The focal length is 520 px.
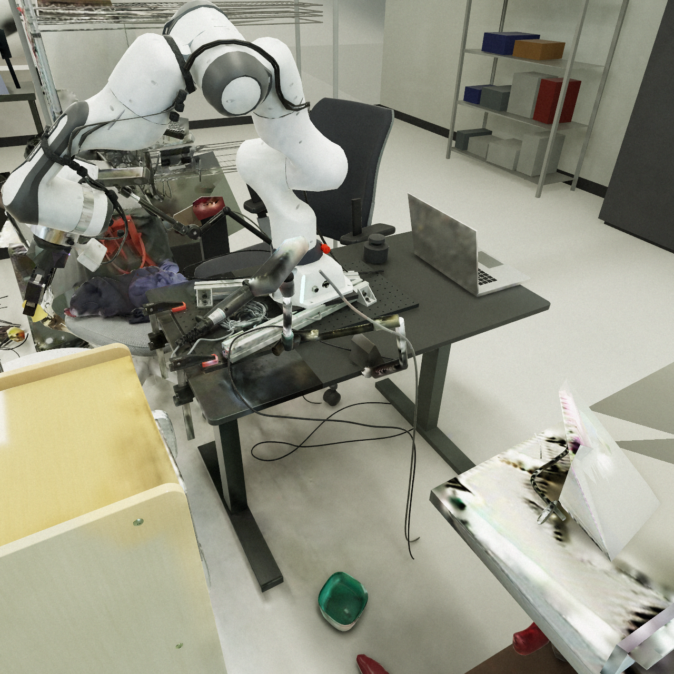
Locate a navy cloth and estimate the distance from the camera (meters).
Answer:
[108, 296], 1.802 meters

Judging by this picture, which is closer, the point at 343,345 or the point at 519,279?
the point at 343,345

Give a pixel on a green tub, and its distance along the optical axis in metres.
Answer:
(347, 591), 1.478 metres

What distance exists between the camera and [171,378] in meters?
2.034

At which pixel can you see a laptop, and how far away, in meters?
[452, 239], 1.446 meters

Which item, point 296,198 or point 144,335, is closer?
point 296,198

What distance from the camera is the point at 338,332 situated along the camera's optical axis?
1.035m

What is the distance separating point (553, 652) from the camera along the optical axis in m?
1.012

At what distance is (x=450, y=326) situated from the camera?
4.423 feet

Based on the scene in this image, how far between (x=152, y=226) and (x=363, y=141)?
2.831 feet

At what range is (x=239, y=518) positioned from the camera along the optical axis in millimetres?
1633

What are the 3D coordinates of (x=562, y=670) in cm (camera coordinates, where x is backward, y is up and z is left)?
(-98.5, -63.7, -43.0)

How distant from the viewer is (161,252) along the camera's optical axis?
197.7 centimetres

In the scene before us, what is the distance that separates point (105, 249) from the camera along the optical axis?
1.170 metres

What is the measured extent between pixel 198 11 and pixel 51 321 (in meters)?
1.438

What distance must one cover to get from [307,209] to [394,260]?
504 mm

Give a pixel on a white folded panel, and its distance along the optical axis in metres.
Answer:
[595, 462], 0.794 metres

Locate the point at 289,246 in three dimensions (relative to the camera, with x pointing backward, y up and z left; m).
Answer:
(-0.874, 0.154, 0.080)

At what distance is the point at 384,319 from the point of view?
3.281ft

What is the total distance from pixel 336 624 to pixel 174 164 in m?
1.890

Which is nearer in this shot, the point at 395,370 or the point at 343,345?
the point at 395,370
